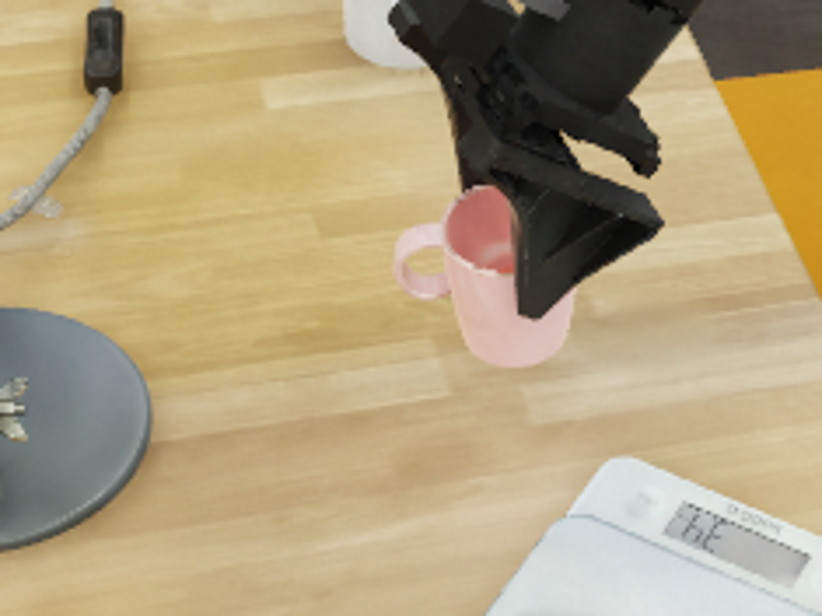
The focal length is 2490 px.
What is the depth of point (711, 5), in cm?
265.2
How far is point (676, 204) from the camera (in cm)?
129.4
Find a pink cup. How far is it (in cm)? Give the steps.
Pixel: (487, 334)
Edges: (439, 224), (544, 360)
Apparent span = sqrt((544 - 439)^2 + (360 - 224)^2) = 172 px
Physical span ≈ 8.0 cm
Depth = focal length * physical span / apparent span = 2490 * 8.0 / 172 = 115.8 cm
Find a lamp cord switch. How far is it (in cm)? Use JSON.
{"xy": [99, 47], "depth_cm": 131.1}
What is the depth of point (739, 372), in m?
1.204
